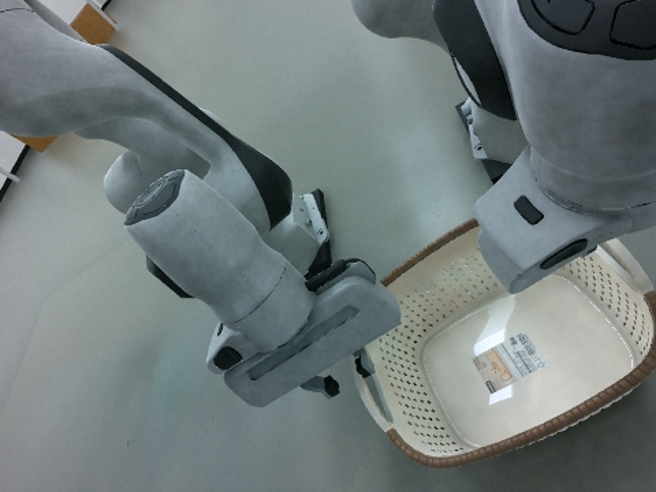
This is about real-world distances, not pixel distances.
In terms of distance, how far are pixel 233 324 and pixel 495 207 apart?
24.1 centimetres

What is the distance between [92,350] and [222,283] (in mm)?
1199

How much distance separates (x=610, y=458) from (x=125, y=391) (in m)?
1.06

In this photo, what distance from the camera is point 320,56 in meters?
1.25

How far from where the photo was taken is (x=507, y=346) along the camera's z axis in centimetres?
54.7

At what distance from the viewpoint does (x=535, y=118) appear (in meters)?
0.19

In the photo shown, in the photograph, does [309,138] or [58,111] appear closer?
[58,111]

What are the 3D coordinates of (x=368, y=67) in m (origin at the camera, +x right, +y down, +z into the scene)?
(0.105, -0.470, 1.064)

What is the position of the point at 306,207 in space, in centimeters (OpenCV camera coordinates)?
(-4.9, -8.8, 90.6)

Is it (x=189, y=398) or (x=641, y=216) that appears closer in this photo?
(x=641, y=216)

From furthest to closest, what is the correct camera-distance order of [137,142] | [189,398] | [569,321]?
[189,398] → [137,142] → [569,321]

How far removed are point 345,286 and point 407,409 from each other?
22.5 centimetres

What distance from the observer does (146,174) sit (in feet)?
1.96

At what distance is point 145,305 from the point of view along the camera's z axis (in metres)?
1.20

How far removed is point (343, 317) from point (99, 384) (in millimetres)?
1078

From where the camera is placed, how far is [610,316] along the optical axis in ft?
1.64

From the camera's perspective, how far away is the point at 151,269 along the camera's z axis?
1.304 ft

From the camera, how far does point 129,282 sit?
134.4 cm

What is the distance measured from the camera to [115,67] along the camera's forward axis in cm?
37.8

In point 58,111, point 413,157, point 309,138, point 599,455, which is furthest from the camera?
point 309,138

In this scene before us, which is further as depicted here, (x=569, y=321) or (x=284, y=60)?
(x=284, y=60)

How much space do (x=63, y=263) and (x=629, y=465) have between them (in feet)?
7.00

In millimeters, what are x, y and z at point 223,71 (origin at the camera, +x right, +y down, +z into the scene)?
(-455, -755, 1720)
